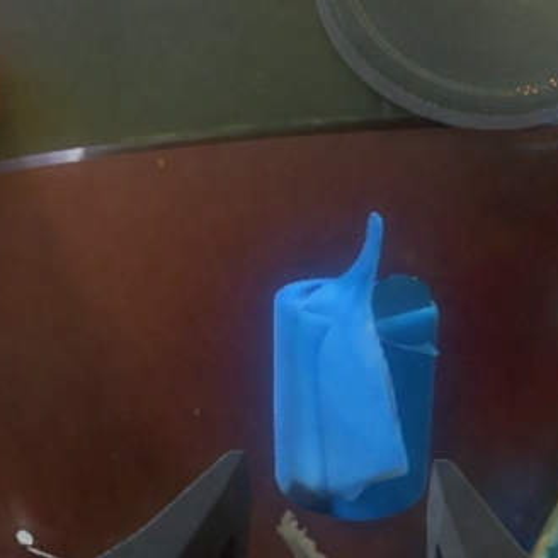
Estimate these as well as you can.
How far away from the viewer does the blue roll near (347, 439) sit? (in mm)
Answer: 159
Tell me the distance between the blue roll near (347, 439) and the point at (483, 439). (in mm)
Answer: 84
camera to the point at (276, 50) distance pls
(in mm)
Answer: 209
